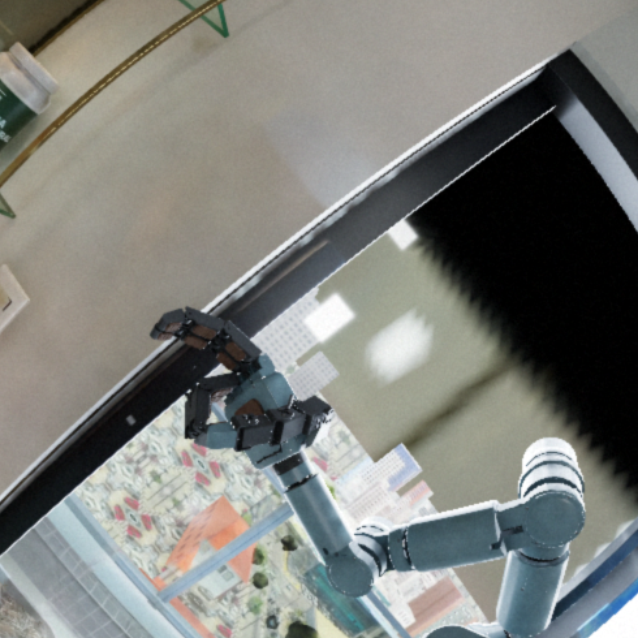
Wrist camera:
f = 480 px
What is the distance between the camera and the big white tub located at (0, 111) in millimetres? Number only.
554

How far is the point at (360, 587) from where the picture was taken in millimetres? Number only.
488

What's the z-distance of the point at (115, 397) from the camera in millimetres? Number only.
681

